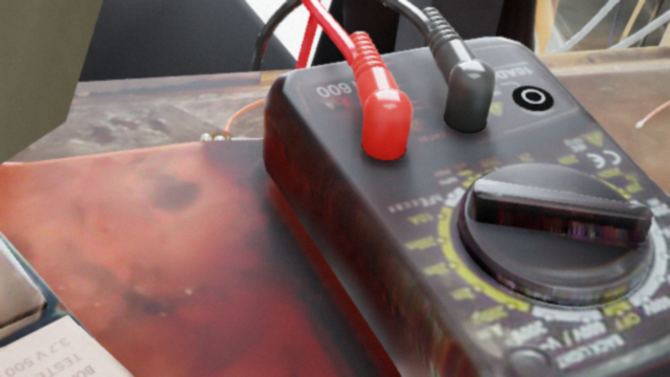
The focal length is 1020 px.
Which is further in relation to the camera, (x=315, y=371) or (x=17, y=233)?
(x=17, y=233)

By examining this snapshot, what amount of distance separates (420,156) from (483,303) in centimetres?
4.0

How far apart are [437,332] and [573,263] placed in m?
0.029

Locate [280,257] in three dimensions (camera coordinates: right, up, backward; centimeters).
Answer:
(-1.2, -1.5, -22.2)

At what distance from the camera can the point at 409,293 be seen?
18.3 cm

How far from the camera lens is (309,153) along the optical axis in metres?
0.210

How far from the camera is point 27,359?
7.26 inches

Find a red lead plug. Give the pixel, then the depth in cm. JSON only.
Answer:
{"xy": [389, 123], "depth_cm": 19.9}

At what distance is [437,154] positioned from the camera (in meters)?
0.209

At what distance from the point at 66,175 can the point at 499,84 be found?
0.333 ft

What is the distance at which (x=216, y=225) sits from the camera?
22.7cm

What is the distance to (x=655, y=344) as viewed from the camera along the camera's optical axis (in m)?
0.176

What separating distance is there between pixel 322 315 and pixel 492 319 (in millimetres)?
46

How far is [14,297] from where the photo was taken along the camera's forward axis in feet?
0.645

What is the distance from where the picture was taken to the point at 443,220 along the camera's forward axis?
0.637 ft

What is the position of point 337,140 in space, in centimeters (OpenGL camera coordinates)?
(0.1, 1.0, -20.9)

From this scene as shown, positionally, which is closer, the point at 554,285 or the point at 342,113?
the point at 554,285

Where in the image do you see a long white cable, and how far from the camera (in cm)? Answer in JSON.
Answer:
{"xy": [601, 12], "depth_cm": 48.3}

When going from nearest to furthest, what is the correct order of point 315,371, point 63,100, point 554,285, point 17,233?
point 63,100 < point 554,285 < point 315,371 < point 17,233
